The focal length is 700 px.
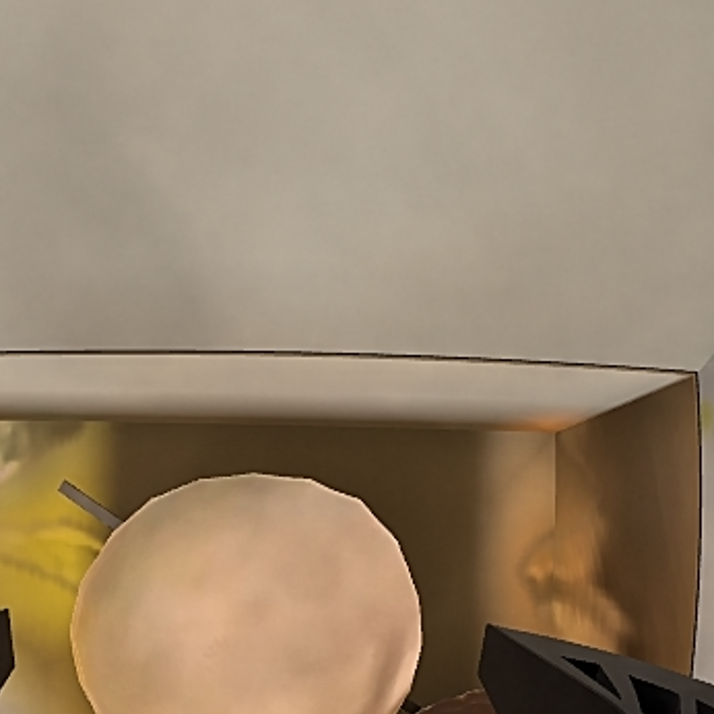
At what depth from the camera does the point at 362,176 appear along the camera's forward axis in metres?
0.087

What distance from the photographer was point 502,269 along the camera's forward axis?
101 mm

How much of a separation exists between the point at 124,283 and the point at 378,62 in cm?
5.1

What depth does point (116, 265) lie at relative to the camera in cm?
9.7

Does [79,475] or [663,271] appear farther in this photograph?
[79,475]

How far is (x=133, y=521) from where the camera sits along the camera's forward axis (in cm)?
12.9

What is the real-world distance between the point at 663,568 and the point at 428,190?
89mm

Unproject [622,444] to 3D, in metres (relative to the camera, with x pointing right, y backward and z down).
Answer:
(0.060, -0.149, 0.018)

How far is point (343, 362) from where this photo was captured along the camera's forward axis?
0.120 meters

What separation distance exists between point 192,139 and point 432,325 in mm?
49

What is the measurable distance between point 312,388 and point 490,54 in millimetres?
82

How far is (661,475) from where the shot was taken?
0.432 feet

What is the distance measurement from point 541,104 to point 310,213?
3.3cm

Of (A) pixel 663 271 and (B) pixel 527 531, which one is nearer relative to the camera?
(A) pixel 663 271

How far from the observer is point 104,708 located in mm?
114

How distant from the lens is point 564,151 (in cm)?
8.3

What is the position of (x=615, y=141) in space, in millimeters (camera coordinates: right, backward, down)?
(33, -82, -27)

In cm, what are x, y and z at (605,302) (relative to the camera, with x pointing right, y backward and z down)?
(4.0, -10.7, -0.9)

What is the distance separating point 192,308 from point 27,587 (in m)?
0.108

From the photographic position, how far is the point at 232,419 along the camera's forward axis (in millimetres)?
172
